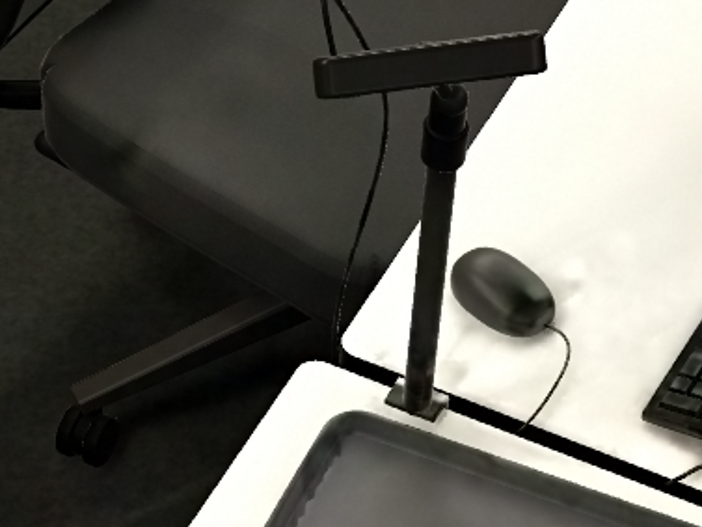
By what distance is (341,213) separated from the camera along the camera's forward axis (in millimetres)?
3301

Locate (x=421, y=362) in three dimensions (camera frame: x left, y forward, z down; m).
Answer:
(-0.058, 2.734, 0.081)

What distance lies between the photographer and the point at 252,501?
106.94 inches

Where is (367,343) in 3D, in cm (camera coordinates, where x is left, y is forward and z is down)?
(-1.4, 285.3, 6.9)

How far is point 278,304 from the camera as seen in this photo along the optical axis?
11.910 feet

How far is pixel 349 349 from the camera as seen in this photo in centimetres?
284.8

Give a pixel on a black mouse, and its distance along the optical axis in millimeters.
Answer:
[501, 287], 2855 millimeters

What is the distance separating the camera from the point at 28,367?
3744 mm

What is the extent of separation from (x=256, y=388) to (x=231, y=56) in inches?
17.47

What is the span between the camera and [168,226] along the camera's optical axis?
339.1cm

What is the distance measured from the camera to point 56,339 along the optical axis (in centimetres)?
377.5

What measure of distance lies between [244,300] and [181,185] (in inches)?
13.13

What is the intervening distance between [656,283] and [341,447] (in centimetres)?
34.4

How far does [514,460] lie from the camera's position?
2.754 metres
